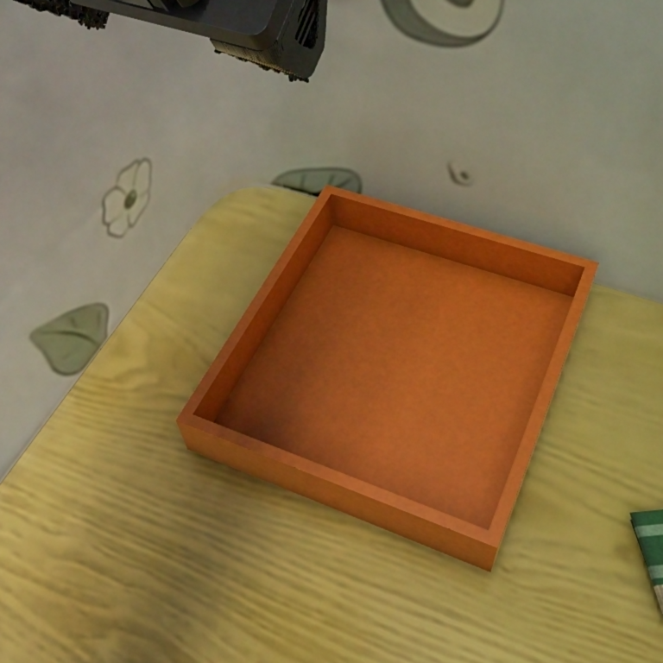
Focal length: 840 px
Input: If I'm looking through this camera, how far away is pixel (312, 343)? Use centimetres. Answer in a sentence.
Output: It's roughly 60.5 cm from the lens.
Input: If I'm looking through this camera, how far away is pixel (659, 564)? Use centimetres. Answer in a sentence.
Output: It's roughly 49.2 cm from the lens.
Input: If I'm looking through this camera, how far away is the box at (453, 393)? Use centimetres. Answer in a sentence.
Output: It's roughly 57.4 cm from the lens.
Input: If I'm looking through this camera, how far away is pixel (630, 577)? Use centimetres. Answer in a sentence.
Output: It's roughly 49.8 cm from the lens.
Input: If I'm looking through this camera, how far away is pixel (251, 295)? Use centimetres. Answer in a sentence.
Output: It's roughly 64.0 cm from the lens.
